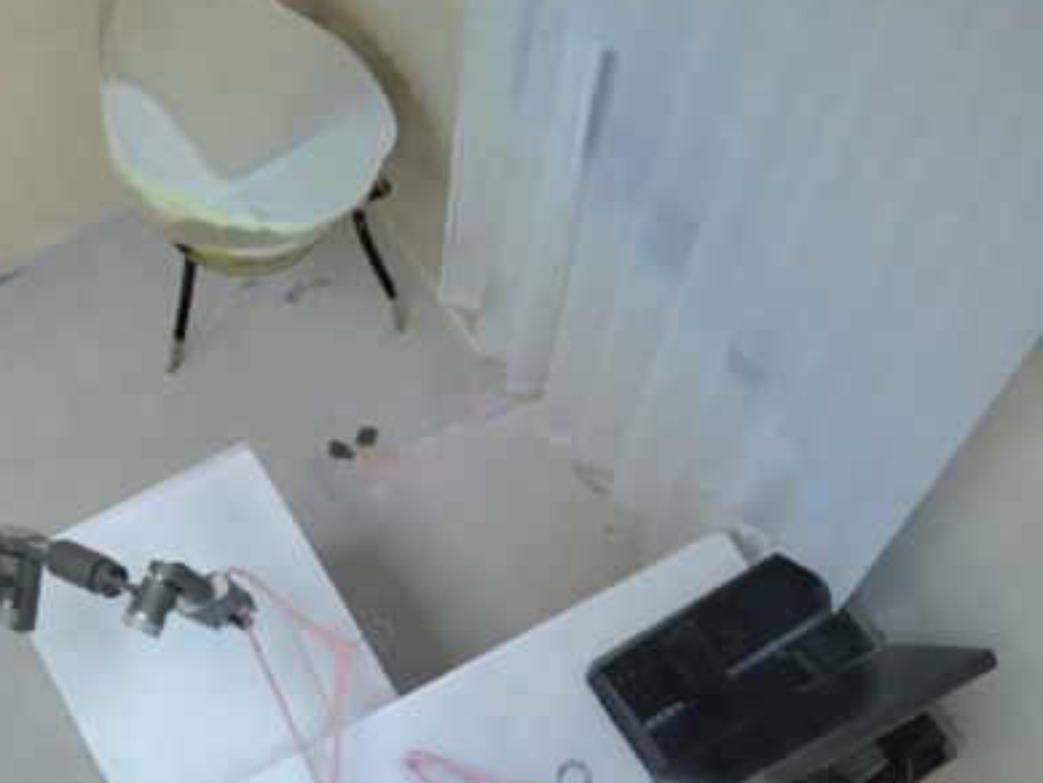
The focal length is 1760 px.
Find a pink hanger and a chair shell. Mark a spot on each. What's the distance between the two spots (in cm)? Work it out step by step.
Pink hanger: at (336, 642), depth ≈ 282.5 cm
Chair shell: at (186, 140), depth ≈ 331.2 cm
Gap in the image plane ≈ 98.8 cm
Depth gap = 331.2 − 282.5 = 48.7 cm
Total distance = √(gap in the image plane² + depth gap²) = √(98.8² + 48.7²) = 110.2 cm
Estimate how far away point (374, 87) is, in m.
3.327
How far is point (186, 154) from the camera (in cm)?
330.2
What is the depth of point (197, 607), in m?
2.656
